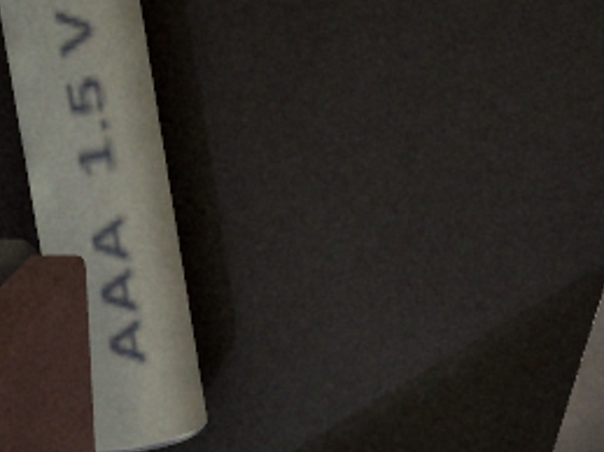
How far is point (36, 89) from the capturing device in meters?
0.134

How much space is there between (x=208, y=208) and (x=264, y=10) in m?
0.016

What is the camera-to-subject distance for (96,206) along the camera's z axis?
5.26 inches

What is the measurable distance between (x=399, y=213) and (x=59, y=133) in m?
0.028

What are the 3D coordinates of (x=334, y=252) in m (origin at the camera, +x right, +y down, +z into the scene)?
(0.003, 0.002, 0.143)

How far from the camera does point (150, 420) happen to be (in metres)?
0.135

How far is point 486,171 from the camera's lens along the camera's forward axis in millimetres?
142

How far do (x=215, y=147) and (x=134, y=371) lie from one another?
0.020 metres

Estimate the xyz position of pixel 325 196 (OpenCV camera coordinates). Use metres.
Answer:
(0.002, -0.002, 0.143)

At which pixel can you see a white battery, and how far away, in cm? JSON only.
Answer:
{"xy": [143, 294], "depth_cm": 13.5}

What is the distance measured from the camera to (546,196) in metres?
0.142

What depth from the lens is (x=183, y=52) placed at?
0.467 feet

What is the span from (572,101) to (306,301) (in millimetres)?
26

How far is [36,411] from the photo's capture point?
92 mm

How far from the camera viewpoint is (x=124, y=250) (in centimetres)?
13.4
